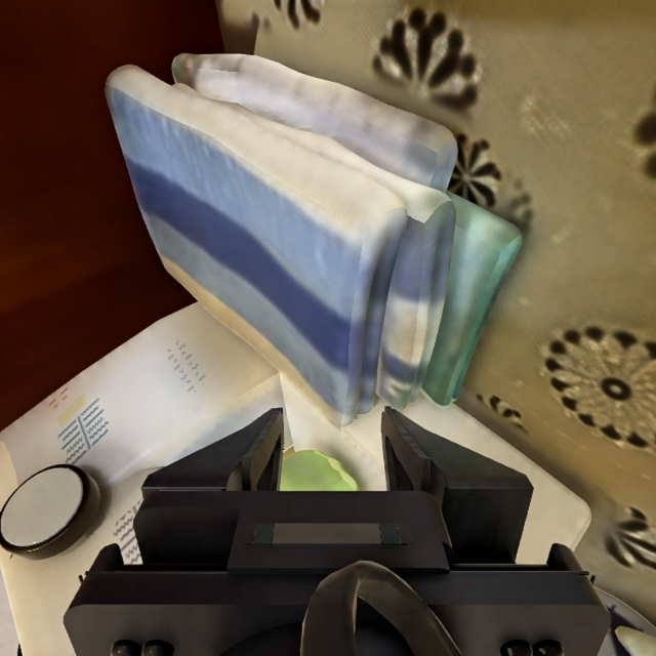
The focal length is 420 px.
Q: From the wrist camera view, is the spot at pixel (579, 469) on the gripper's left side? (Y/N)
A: N.
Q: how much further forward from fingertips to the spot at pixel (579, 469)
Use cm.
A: That'd be 3.7 centimetres.
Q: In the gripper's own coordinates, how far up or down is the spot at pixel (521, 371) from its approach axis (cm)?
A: The gripper's vertical error to the spot at pixel (521, 371), expressed in its own frame, is 1.1 centimetres down.
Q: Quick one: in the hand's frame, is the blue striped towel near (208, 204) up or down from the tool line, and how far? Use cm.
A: The TCP, moving up or down in the gripper's own frame to center on the blue striped towel near (208, 204), needs to go 7.4 centimetres up.
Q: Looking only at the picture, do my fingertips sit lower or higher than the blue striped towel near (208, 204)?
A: In the picture, the fingertips appear lower than the blue striped towel near (208, 204).
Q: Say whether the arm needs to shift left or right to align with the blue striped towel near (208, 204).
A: For the blue striped towel near (208, 204), it's left.
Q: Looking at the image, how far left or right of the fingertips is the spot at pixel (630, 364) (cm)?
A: Should be 13.2 centimetres to the right.
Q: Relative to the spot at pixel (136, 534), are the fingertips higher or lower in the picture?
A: The fingertips are higher in the picture.
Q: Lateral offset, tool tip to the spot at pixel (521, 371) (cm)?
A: For the spot at pixel (521, 371): 10.8 centimetres to the right.
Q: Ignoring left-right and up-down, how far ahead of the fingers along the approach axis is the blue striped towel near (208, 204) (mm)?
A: 118 millimetres along the approach axis.
